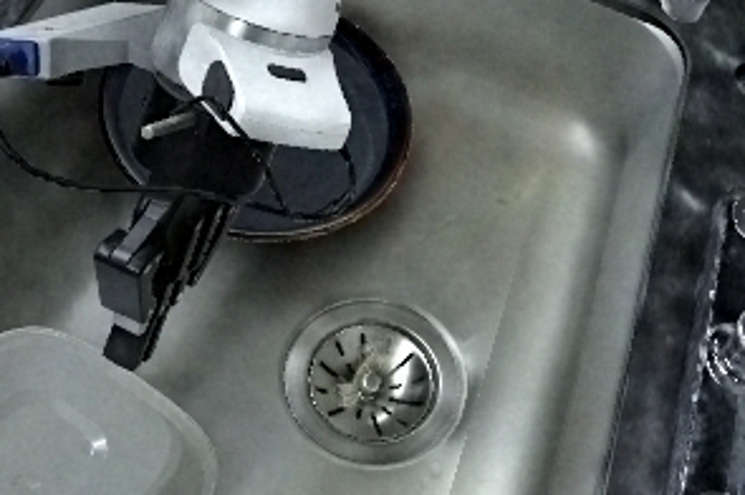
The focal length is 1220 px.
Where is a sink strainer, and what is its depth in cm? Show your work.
Position in the image: (349, 375)
Edge pixels: (315, 355), (426, 410)
Size in the image = √((426 - 315)² + (410 - 355)²) = 124 px
Physical size ≈ 8.2 cm
Distance from the camera = focal length · physical size / size in the image = 1220 · 8.2 / 124 = 80.7 cm
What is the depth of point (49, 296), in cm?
76.2
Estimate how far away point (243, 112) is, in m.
0.585
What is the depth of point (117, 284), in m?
0.642
